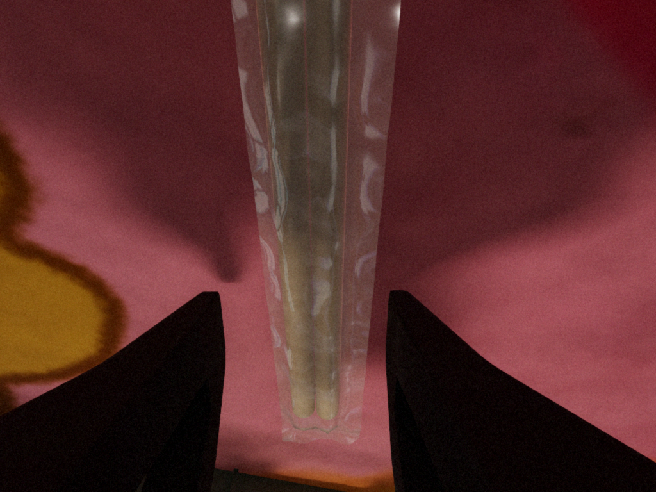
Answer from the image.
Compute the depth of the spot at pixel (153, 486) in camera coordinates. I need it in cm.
~9.0 centimetres
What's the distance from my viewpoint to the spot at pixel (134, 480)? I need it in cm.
~6.4 centimetres
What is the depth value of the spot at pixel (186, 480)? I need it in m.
~0.090 metres
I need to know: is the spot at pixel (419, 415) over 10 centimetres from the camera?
No
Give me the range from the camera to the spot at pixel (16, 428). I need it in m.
~0.057 metres
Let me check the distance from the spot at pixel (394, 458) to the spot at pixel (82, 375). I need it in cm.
~4.9 centimetres
